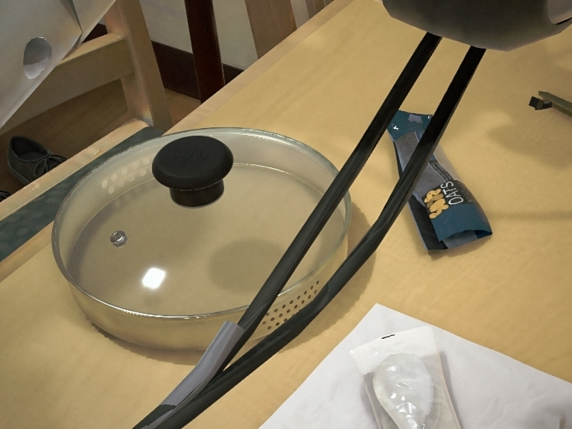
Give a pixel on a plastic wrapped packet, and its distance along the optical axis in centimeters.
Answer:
(398, 390), 70.2 centimeters

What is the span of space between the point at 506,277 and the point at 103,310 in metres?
0.266

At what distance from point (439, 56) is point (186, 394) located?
756 millimetres

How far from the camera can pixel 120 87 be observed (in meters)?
2.475

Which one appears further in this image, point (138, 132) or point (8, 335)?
point (138, 132)

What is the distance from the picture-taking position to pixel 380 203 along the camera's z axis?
87.6 centimetres

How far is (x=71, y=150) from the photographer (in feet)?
7.593

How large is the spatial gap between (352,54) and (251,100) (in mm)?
104

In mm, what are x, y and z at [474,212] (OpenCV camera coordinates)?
(130, -1, 837)

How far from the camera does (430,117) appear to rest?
929 mm

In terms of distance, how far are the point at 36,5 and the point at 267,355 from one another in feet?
0.459

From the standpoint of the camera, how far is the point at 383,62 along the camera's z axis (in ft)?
3.355

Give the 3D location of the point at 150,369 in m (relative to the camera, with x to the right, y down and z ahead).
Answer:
(-0.086, 0.098, 0.767)

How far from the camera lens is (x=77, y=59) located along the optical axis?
1.489 m

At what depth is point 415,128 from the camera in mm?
919

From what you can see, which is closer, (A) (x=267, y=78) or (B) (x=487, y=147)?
(B) (x=487, y=147)

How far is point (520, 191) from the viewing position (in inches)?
34.35

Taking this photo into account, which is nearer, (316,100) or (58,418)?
(58,418)
